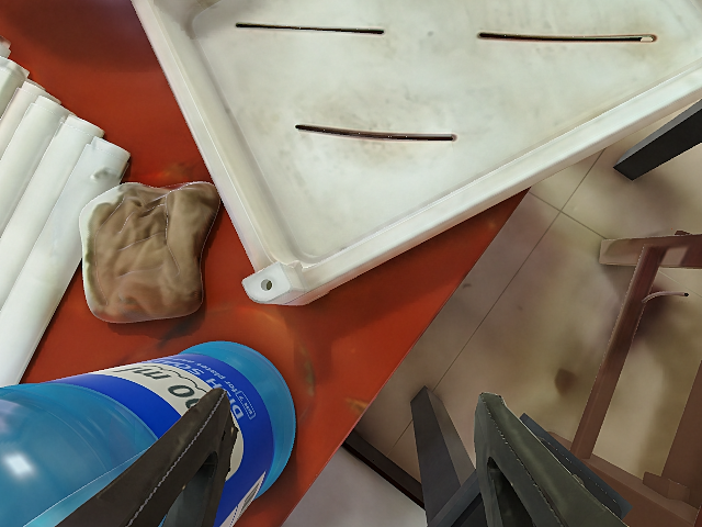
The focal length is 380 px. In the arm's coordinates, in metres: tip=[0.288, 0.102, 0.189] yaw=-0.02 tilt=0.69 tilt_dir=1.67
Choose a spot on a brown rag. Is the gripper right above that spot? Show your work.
Brown rag: pixel (142, 271)
Going straight down, the gripper lands at: (381, 343)
Error right in the picture ≈ -0.179 m
Error up in the picture ≈ 0.052 m
Picture right, in the arm's axes = (cos(yaw), sin(yaw)) = (cos(-0.02), sin(-0.02)) = (1.000, -0.020)
Picture up, in the arm's axes = (-sin(yaw), cos(yaw)) = (0.020, 1.000)
Move = error right × picture right + error up × picture up = -0.179 × (1.000, -0.020) + 0.052 × (0.020, 1.000) = (-0.178, 0.056) m
Goal = tip + move = (0.288, 0.102) + (-0.178, 0.056) = (0.110, 0.158) m
Length of the move = √((-0.178)² + 0.056²) = 0.187 m
Lined up (within 0.02 m)? 0.187 ≥ 0.02, so no
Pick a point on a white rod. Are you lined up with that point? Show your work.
White rod: pixel (40, 200)
Going straight down, the gripper lands at: (381, 343)
Error right in the picture ≈ -0.284 m
Error up in the picture ≈ 0.113 m
Picture right, in the arm's axes = (cos(yaw), sin(yaw)) = (cos(-0.02), sin(-0.02)) = (1.000, -0.020)
Picture up, in the arm's axes = (-sin(yaw), cos(yaw)) = (0.020, 1.000)
Move = error right × picture right + error up × picture up = -0.284 × (1.000, -0.020) + 0.113 × (0.020, 1.000) = (-0.282, 0.119) m
Goal = tip + move = (0.288, 0.102) + (-0.282, 0.119) = (0.006, 0.221) m
Length of the move = √((-0.282)² + 0.119²) = 0.306 m
Lined up (within 0.02 m)? 0.306 ≥ 0.02, so no
